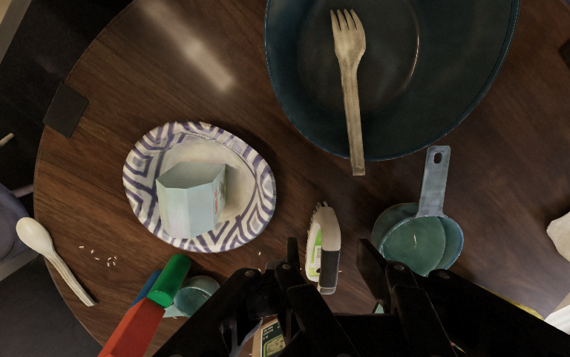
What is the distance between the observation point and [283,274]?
109 mm

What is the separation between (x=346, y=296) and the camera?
13.64 inches

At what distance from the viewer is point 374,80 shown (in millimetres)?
229

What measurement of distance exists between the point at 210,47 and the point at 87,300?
0.385 m

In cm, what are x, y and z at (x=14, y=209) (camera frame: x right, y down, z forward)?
(-118.5, 13.5, 99.6)

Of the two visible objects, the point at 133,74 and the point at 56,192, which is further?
the point at 56,192

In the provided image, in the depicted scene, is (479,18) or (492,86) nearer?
(479,18)

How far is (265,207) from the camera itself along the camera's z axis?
0.797ft

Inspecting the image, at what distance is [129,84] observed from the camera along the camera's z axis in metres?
0.226

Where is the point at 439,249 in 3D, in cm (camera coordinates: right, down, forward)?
(18.1, 8.3, 26.7)

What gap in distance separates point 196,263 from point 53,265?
0.192m

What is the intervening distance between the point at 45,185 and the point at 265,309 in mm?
316

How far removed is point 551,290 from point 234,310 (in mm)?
522

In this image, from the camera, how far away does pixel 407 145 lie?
0.195 metres

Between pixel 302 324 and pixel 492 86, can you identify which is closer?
pixel 302 324

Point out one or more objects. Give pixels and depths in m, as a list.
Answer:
- green cylinder (167,288): 0.258 m
- plastic fork (350,49): 0.187 m
- pale blue box (197,199): 0.202 m
- red block (145,314): 0.241 m
- cream utensil (36,236): 0.281 m
- white scrub brush (325,241): 0.231 m

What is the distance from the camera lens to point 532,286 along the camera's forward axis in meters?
0.349

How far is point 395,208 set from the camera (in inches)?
10.02
